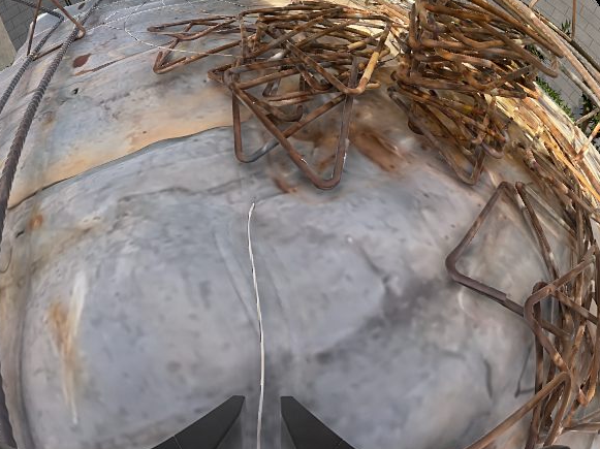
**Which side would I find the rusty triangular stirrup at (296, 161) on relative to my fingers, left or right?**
Right

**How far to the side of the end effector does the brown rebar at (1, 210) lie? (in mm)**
Left: 173mm

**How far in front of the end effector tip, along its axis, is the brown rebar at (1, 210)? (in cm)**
3.3cm

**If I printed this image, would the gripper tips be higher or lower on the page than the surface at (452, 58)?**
Lower

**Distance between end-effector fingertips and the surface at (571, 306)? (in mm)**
199mm

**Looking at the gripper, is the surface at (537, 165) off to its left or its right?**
Right

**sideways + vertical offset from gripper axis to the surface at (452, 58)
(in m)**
Right: 0.119m / up: 0.175m

